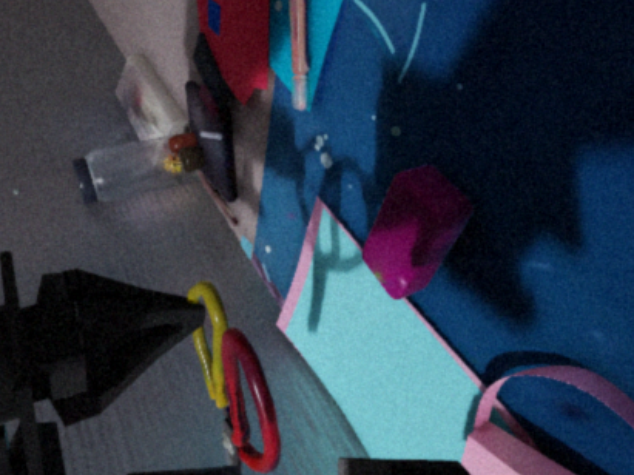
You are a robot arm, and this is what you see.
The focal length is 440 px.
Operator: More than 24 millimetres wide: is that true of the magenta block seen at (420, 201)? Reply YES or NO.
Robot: YES
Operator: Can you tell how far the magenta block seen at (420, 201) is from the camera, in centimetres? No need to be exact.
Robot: Roughly 26 centimetres.
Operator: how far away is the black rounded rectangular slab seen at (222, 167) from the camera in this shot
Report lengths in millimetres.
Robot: I'd estimate 587 millimetres.
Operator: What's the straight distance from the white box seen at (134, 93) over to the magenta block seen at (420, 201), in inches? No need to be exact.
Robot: I'd say 26 inches.
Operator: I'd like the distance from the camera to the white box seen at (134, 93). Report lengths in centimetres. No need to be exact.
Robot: 79 centimetres.
